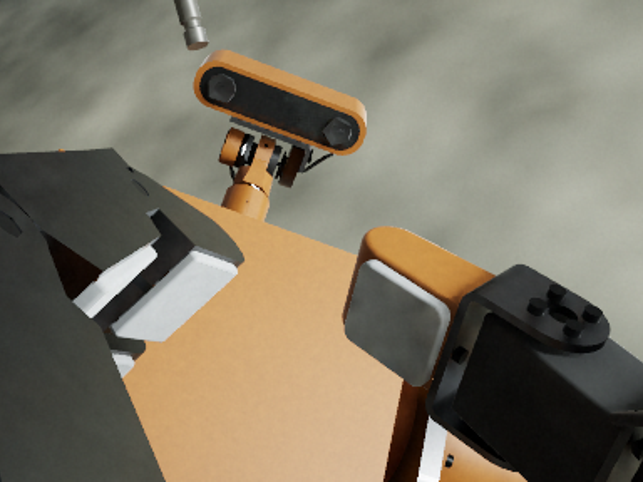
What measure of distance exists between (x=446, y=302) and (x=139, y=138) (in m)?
1.687

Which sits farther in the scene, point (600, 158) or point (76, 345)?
point (600, 158)

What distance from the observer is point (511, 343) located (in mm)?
176

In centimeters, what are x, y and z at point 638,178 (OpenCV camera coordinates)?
(42.4, -8.4, 115.7)

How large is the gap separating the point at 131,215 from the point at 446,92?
4.352ft

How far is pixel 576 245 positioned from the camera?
1.140 meters

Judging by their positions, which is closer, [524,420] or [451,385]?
[524,420]

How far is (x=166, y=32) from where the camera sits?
2028 mm

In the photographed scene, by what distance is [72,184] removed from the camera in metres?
0.143

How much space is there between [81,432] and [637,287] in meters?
1.057

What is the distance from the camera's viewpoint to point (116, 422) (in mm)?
97

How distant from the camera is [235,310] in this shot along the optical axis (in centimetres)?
61.4

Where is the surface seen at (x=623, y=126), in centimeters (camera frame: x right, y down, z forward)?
(42.6, -16.2, 122.2)

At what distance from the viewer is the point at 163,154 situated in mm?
1725

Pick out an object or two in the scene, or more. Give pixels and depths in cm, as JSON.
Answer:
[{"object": "engine valve", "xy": [196, 34], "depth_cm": 19.1}]

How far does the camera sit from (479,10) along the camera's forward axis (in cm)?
152.6

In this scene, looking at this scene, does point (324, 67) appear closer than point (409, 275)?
No

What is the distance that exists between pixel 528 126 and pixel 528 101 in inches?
2.12
